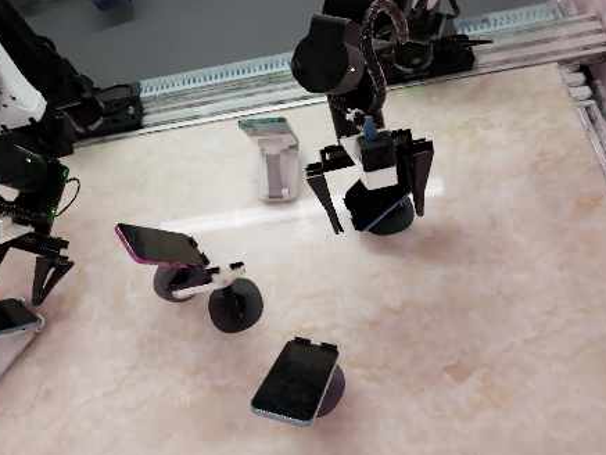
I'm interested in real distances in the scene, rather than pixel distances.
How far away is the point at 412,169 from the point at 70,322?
577 mm

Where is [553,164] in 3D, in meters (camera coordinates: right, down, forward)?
(0.379, -0.096, 0.787)

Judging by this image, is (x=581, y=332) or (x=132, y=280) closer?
(x=581, y=332)

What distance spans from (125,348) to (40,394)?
5.67 inches

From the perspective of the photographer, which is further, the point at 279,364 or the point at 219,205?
the point at 219,205

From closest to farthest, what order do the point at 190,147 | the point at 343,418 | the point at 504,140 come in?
the point at 343,418 < the point at 504,140 < the point at 190,147

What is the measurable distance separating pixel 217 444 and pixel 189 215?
1.188ft

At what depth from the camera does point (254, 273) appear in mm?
775

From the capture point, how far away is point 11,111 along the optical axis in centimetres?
68.0

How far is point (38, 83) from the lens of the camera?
785 millimetres

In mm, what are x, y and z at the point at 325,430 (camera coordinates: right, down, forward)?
(28, 268, 665)

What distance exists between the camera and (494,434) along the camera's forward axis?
639mm

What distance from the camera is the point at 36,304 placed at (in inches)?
27.65

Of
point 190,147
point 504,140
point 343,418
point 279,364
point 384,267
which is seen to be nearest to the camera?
point 279,364

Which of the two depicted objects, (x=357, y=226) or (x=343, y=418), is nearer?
(x=343, y=418)

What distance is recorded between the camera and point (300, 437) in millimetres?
665

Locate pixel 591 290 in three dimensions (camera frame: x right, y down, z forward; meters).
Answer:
(0.385, 0.084, 0.700)

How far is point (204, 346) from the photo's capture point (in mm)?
735

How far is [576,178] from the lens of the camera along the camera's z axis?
772mm

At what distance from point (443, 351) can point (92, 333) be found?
0.525 meters

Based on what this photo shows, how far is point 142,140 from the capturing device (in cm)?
92.3

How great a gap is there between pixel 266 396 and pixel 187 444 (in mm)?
199

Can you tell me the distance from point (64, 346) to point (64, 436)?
13.4 cm
